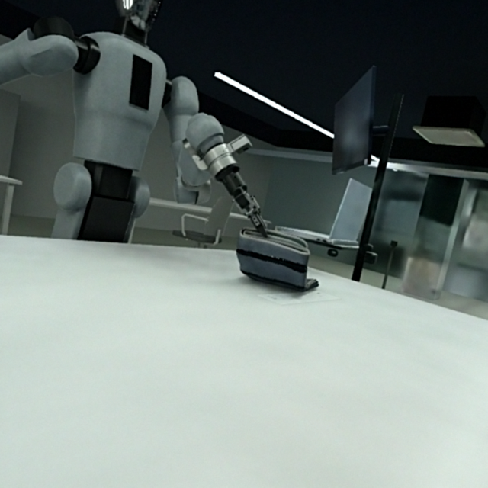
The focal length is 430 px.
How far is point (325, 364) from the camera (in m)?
0.616
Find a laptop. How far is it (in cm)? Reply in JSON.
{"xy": [354, 210], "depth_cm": 176.6}
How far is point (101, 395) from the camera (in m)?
0.401
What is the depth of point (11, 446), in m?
0.306
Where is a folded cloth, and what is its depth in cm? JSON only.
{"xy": [296, 269], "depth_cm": 102.8}
